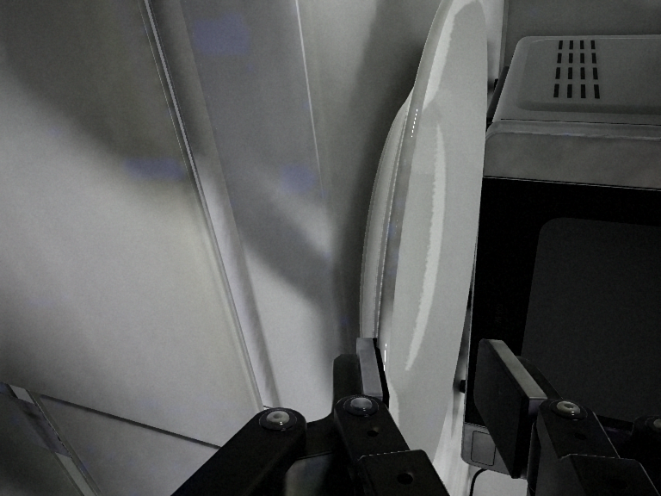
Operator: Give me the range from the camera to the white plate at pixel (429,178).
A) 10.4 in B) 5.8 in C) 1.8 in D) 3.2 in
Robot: A
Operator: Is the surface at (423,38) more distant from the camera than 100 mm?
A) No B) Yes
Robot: B
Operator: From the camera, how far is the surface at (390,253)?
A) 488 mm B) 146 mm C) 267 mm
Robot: B
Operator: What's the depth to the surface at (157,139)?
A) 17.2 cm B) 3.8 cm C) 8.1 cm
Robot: A
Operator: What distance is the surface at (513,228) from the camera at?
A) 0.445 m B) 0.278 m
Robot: A
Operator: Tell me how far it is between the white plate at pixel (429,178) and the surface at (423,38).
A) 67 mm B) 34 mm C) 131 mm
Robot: A
